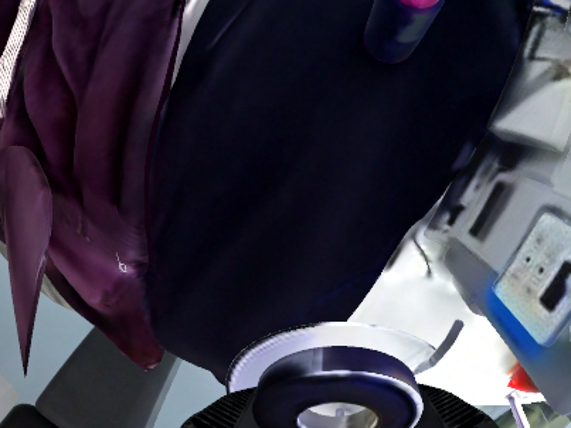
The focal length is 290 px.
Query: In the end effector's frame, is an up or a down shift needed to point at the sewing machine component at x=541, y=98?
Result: up
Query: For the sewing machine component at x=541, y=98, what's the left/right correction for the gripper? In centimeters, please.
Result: 15.4 cm to the right
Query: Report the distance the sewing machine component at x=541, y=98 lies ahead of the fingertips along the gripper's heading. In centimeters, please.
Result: 1.4 cm
